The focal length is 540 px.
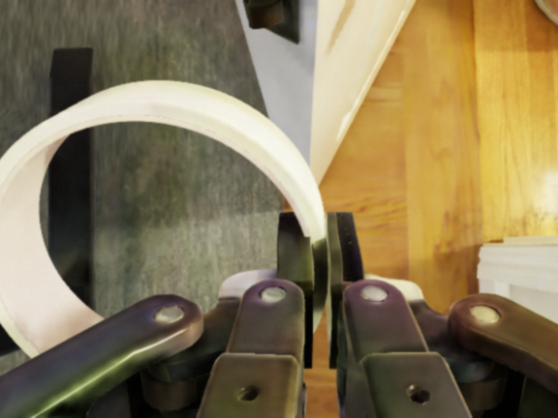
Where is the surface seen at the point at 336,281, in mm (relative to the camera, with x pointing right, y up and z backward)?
(12, -14, -107)

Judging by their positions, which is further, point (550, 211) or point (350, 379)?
point (550, 211)

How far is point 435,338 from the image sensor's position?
0.311 ft

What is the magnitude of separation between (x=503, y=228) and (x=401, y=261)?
21.9 cm

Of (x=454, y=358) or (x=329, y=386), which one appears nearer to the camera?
(x=454, y=358)

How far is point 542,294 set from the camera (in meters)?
0.805

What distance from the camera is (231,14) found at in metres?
1.132

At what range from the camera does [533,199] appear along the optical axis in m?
1.082

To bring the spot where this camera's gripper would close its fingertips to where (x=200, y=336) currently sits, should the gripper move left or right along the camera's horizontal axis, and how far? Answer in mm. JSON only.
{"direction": "left", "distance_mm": 24}

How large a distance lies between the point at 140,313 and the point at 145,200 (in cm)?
104.8

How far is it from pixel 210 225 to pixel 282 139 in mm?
979

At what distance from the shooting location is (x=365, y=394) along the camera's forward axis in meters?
0.074

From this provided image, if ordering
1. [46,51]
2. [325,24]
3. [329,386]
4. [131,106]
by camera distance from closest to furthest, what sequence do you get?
[131,106] < [325,24] < [329,386] < [46,51]

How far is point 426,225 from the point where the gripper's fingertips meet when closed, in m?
0.989

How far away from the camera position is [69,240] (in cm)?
100.5

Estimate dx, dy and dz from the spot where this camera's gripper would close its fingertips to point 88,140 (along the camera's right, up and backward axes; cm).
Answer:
(-36.4, 13.8, -87.1)

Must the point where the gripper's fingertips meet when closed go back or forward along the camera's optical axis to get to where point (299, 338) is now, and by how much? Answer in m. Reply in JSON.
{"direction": "back", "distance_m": 0.057}

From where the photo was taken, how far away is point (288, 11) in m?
0.193

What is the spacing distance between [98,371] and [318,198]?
73 millimetres

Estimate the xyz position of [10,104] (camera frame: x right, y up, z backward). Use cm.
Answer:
(-55.8, 21.9, -114.0)

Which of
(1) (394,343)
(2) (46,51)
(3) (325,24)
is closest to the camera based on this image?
(1) (394,343)

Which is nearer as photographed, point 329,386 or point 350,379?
point 350,379

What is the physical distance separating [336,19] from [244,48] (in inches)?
36.57

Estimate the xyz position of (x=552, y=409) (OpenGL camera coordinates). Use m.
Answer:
(0.045, -0.033, -0.088)

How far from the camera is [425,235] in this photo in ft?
3.567

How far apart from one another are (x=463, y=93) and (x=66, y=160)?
2.617 feet

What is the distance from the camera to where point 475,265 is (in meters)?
1.078
